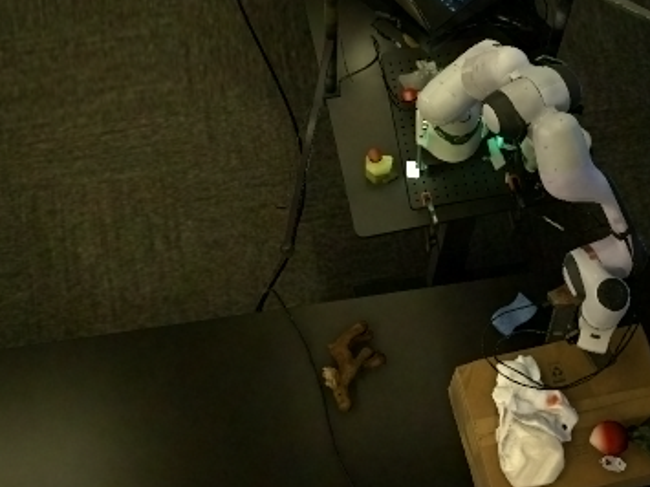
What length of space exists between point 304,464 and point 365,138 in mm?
863

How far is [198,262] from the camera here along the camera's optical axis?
4.461 metres

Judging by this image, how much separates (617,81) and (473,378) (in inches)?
67.21

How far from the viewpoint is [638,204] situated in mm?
4519

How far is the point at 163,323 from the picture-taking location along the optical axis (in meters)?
4.397

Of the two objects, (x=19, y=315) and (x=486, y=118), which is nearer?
(x=486, y=118)

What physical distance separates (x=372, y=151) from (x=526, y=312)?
586 mm

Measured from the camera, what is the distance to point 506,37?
372.4cm

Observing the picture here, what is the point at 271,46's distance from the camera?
470.8 cm

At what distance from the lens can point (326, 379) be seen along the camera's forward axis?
3.541m

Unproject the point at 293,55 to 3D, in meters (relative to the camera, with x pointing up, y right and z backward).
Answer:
(0.642, -0.106, -4.696)

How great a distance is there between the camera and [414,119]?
3.637 meters

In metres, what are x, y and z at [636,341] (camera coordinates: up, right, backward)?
(-0.234, 0.744, -3.354)

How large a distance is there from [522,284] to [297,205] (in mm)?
790

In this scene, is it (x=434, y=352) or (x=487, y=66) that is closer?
(x=487, y=66)

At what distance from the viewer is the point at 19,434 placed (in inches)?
139.64

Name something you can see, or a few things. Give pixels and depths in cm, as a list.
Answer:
- brown plush toy (341, 383): 353.4 cm
- red toy (612, 443): 320.2 cm
